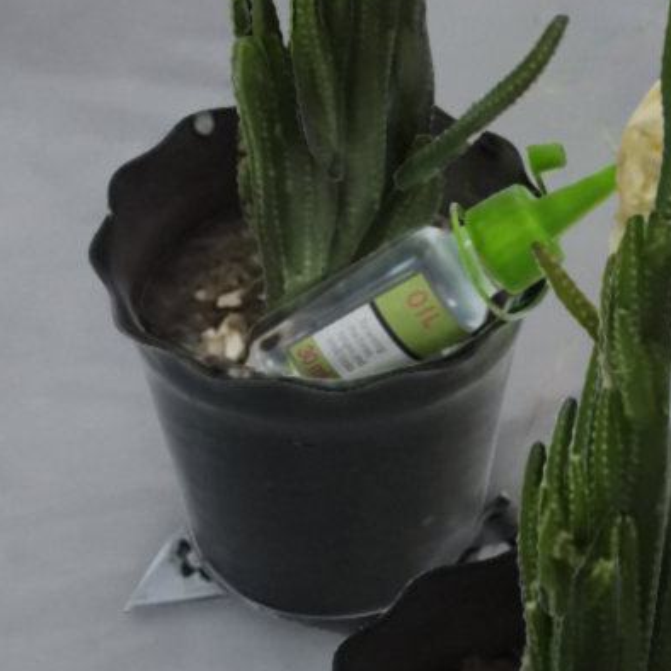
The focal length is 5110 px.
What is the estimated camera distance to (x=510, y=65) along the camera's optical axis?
1520mm

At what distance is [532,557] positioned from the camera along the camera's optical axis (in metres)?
1.13

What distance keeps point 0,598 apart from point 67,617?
19 mm

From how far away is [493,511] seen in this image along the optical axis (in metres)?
1.36

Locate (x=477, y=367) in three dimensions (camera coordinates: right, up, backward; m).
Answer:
(0.036, -0.008, -1.286)

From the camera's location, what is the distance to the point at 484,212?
127.1 cm

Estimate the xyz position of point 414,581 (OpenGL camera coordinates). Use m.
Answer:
(0.019, -0.058, -1.202)

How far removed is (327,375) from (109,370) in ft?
0.50

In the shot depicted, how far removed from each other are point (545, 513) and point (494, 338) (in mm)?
166

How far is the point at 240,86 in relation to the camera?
1.27 m

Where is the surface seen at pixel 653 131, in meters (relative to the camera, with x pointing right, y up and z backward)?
(0.075, 0.048, -1.206)

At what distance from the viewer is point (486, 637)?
47.79 inches

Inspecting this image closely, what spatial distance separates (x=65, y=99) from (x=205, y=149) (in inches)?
7.07

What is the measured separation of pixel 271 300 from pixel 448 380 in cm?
5.7

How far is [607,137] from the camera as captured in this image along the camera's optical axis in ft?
4.90

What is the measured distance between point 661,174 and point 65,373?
1.268 feet

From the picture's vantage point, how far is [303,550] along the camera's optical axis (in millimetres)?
1320

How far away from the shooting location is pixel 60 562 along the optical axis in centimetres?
136.2
